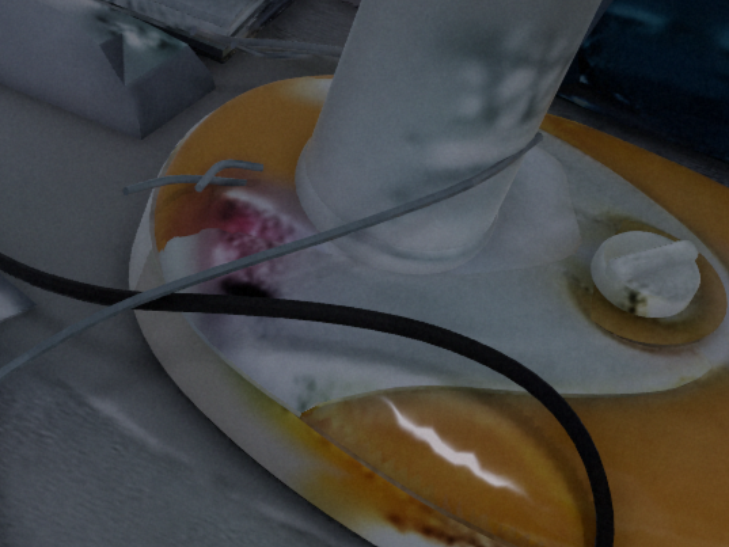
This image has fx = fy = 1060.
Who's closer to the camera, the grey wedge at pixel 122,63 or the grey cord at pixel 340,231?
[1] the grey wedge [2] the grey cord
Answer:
2
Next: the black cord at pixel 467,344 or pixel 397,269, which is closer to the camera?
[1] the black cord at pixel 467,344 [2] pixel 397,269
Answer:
1
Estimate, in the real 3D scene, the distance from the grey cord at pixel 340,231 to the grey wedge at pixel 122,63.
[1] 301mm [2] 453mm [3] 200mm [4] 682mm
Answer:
3
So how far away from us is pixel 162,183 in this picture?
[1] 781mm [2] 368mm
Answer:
2
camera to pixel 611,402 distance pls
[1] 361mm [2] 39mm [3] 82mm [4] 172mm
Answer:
1
